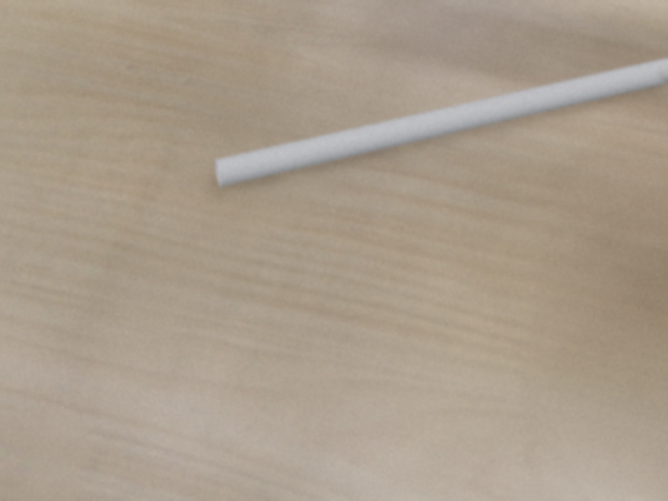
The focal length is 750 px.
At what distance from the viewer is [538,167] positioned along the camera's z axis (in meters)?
0.34

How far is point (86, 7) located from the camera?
375 millimetres

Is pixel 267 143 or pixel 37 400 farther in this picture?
pixel 267 143

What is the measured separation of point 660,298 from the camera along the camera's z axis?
311 mm

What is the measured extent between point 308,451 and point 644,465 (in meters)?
0.12

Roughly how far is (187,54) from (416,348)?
18.4 cm

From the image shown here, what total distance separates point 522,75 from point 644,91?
0.06 m

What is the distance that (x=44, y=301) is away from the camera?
292 millimetres

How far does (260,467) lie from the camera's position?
0.27 meters

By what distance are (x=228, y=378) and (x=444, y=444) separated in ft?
0.27

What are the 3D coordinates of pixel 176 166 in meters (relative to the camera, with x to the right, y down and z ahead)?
(-0.070, -0.037, 0.329)

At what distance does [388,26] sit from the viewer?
0.38 m

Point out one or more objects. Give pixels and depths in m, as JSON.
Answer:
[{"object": "white drinking straw", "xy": [354, 146], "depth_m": 0.329}]

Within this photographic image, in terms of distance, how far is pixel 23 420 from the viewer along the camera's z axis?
0.877 feet

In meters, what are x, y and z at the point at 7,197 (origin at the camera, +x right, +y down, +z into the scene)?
(-0.140, -0.023, 0.315)

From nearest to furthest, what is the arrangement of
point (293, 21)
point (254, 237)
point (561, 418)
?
point (561, 418)
point (254, 237)
point (293, 21)

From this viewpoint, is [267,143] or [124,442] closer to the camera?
[124,442]

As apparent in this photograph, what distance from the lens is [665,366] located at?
0.30 m
